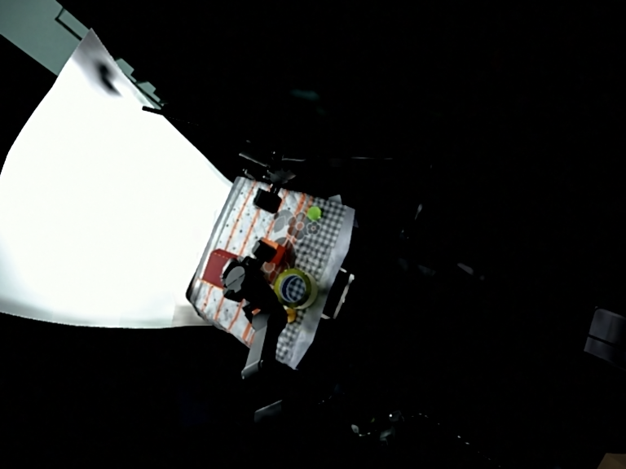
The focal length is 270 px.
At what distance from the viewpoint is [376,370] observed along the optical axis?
820mm

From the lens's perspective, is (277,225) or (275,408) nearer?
(275,408)

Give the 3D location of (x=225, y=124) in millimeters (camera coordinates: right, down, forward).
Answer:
(-326, -411, 925)

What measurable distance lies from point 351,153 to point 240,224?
63.7 cm

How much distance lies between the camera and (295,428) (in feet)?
1.098

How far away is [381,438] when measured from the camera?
29.44 inches

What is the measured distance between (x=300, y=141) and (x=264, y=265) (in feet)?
1.675

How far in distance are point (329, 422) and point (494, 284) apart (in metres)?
1.080

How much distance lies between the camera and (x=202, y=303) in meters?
0.906

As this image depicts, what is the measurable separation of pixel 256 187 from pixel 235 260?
0.387 meters

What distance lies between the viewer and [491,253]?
117.9 centimetres

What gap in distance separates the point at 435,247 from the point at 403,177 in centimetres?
42.0

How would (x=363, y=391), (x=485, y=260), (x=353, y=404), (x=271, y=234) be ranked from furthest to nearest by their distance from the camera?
(x=485, y=260) → (x=271, y=234) → (x=363, y=391) → (x=353, y=404)

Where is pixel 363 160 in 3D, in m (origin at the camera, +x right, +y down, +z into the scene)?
(0.074, -0.107, 0.380)

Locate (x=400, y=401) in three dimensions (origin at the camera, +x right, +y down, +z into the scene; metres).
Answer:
(0.318, 0.605, 0.829)

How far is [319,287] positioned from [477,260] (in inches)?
35.57

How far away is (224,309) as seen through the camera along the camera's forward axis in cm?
87.1

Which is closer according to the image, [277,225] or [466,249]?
[277,225]

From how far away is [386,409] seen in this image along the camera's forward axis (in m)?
0.836

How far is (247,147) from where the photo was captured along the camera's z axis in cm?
48.5

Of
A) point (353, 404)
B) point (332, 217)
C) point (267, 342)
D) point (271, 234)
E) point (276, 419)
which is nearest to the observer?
point (276, 419)

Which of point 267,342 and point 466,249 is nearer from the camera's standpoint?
point 267,342

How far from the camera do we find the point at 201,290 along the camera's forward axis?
3.024 feet
